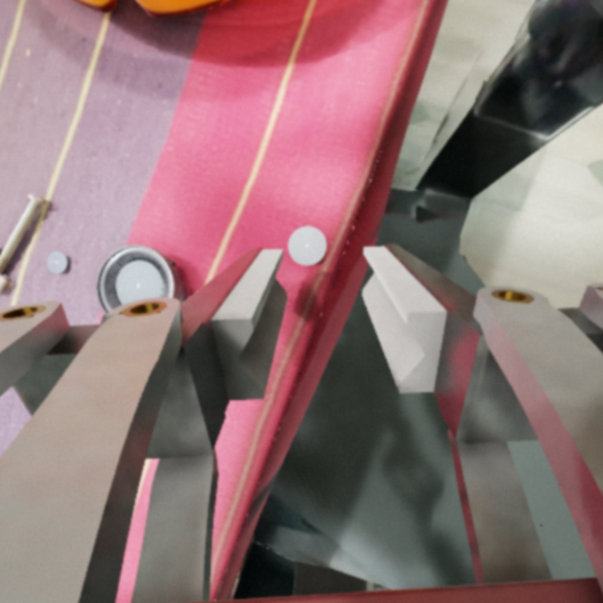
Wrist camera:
<question>How far must the end effector travel sideways and vertically to aim directly at the small grey disc seen at x=309, y=251 (meters)?</question>
<answer>0.006 metres to the left; 0.005 metres up.</answer>
<question>Which is closest to the pincers, the spot at x=309, y=9 or the long metal pin seen at x=9, y=247?</question>
<answer>The spot at x=309, y=9.</answer>
<question>What move in the plane perpendicular to the gripper's axis makes the tool tip face the spot at x=339, y=228 head-on (meters)?</question>
<answer>0.007 metres to the right; 0.013 metres up.</answer>
<question>Please tell me the depth of the small grey disc seen at x=309, y=251 as seen from the camera. (Unit: meters)</question>
<answer>Around 0.129 metres.</answer>
<question>what's the side-to-side gap from the fingers to the spot at x=355, y=118
(Unit: meters)</question>
<answer>0.015 metres to the right.</answer>
<question>Tell me how much farther the gripper must advance to line up with the spot at x=355, y=118. (Unit: meters)</question>
<answer>Around 0.040 metres.</answer>
<question>Give the along-axis distance from the fingertip plane to the spot at x=339, y=228. (Unit: meters)</question>
<answer>Around 0.021 metres.</answer>
<question>Which direction along the image's vertical axis must the gripper shift to point at the spot at x=355, y=118?</question>
<answer>Up.</answer>
